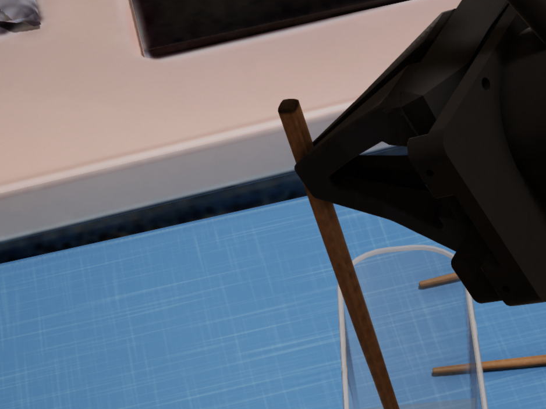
Give me the depth of the brown wooden chopstick near (357, 300). I need it in inches. Round it.
24 inches
Give me the depth of pixel (491, 358). I need it in inches. Round it.
35 inches
Give me the depth of pixel (139, 238). I need it in inches. Round it.
39 inches
Give me the depth of pixel (360, 323). I need it in inches. Round it.
24 inches
Give me the depth of pixel (461, 141). I need it in inches. Round it.
19 inches
Give me the depth of pixel (260, 14). I need it in inches. Round it.
41 inches
distance camera pixel (226, 0)
I need it in inches. Round it.
42 inches
